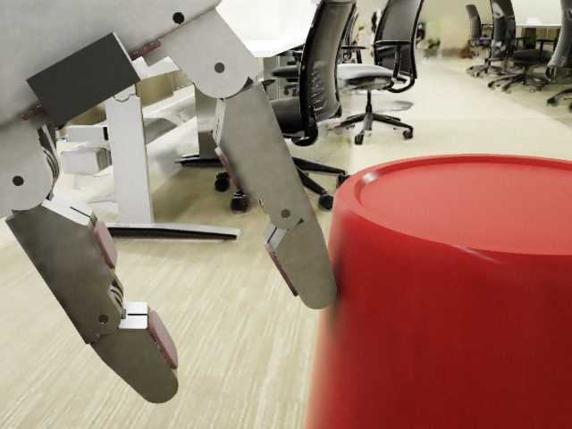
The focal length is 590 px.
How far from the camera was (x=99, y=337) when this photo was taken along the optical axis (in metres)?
0.306

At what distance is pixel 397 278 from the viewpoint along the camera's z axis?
0.287m

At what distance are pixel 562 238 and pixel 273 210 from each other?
0.467 feet

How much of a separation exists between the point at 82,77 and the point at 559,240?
0.753 feet

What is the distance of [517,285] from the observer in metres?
0.258

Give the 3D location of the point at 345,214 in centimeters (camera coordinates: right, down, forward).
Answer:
(3.3, 0.0, 32.5)

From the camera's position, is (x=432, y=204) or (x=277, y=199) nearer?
(x=277, y=199)

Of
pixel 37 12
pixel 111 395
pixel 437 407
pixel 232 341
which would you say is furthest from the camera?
pixel 232 341

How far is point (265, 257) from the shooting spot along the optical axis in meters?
2.123

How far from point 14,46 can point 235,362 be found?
1292mm

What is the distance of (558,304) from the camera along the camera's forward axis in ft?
0.842

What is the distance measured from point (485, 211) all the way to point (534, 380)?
0.318 ft

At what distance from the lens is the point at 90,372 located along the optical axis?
4.739 feet

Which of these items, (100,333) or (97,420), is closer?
(100,333)

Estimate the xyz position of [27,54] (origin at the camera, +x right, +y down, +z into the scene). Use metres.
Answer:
(-0.113, -0.070, 0.256)

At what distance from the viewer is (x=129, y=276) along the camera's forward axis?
1998 millimetres

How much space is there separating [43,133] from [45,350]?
4.646 feet

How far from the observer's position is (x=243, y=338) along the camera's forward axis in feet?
5.184

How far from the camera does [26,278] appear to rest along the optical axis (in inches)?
79.12

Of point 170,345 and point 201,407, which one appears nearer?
point 170,345

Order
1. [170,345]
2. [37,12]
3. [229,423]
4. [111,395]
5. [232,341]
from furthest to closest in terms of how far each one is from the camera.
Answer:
[232,341]
[111,395]
[229,423]
[170,345]
[37,12]

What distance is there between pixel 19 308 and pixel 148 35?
5.706 feet

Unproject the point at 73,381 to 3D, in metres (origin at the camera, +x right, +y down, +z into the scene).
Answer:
(-0.510, 0.401, 1.410)
